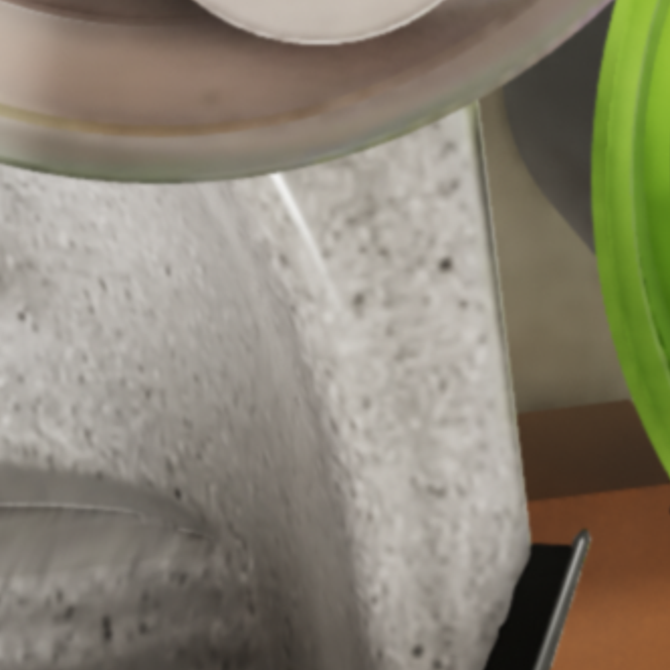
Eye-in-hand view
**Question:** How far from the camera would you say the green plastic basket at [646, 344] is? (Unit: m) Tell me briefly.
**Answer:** The green plastic basket at [646, 344] sits about 0.512 m away.

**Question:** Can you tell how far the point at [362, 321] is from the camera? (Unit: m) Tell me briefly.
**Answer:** I'd say 0.299 m.

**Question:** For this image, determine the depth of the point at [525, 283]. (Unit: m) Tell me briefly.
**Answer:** Somewhere near 1.221 m.

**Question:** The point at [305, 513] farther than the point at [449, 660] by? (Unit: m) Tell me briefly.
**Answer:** It's 0.052 m deeper.

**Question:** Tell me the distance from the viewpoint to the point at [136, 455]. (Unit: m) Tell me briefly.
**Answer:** Depth: 0.457 m.

